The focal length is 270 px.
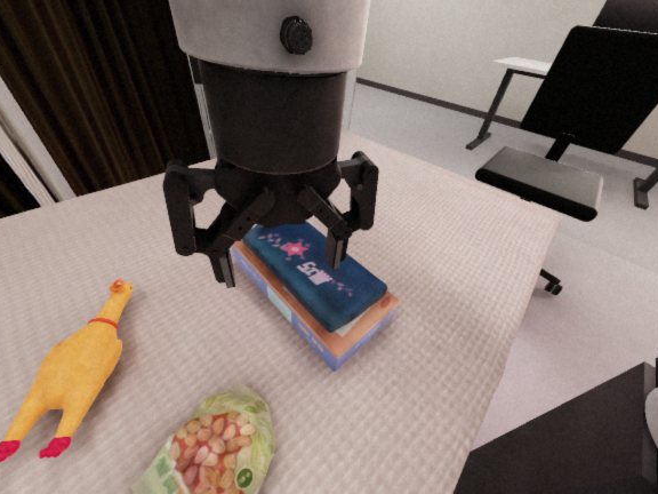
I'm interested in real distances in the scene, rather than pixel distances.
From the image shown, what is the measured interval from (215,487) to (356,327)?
0.511 ft

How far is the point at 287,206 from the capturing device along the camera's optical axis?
0.188 meters

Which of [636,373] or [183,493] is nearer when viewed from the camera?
[183,493]

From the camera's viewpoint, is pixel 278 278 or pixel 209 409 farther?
pixel 278 278

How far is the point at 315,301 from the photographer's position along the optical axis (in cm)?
26.1

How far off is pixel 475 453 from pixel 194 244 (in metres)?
0.726

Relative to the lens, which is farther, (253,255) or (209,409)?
(253,255)

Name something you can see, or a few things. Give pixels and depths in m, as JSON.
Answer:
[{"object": "orange rubber chicken", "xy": [70, 388], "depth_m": 0.211}, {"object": "snack box", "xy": [315, 336], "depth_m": 0.260}]

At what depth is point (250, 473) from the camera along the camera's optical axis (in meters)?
0.189

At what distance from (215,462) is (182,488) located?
23 millimetres

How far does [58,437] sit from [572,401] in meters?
0.578

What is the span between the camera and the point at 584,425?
32.5 cm

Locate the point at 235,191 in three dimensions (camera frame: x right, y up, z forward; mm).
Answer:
(-58, 34, 169)

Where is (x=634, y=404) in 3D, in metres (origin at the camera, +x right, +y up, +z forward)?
(0.321, -0.166, 0.277)

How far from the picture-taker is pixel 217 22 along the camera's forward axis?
0.097 m

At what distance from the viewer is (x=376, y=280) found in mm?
288

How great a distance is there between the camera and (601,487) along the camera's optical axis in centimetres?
25.6

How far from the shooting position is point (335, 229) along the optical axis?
21.5 cm
